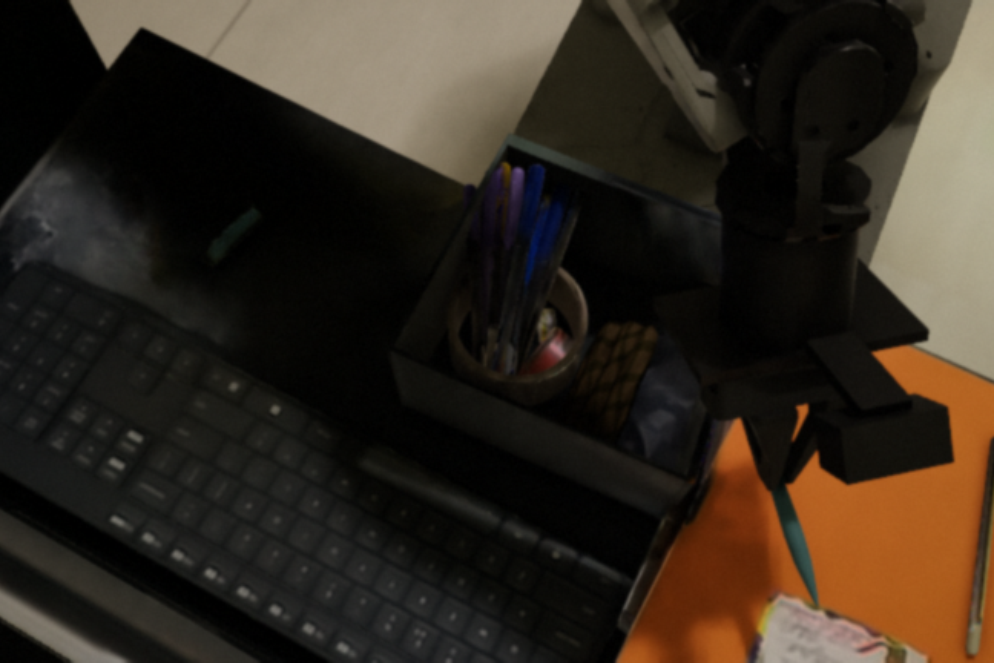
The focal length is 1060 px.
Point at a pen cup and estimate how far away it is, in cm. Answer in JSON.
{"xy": [560, 375], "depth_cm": 64.9}
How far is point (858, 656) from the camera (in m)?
0.566
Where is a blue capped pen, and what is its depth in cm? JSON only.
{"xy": [513, 281], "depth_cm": 64.9}
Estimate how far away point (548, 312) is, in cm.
69.4
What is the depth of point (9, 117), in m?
0.719
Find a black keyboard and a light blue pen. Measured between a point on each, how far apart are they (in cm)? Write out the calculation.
Black keyboard: at (155, 445), depth: about 66.7 cm
Light blue pen: at (786, 522), depth: about 52.5 cm
Gap across the image: about 35.3 cm
Depth gap = 66.7 - 52.5 = 14.2 cm
Straight-line distance = sqrt(gap across the image^2 + depth gap^2) = sqrt(35.3^2 + 14.2^2) = 38.0 cm
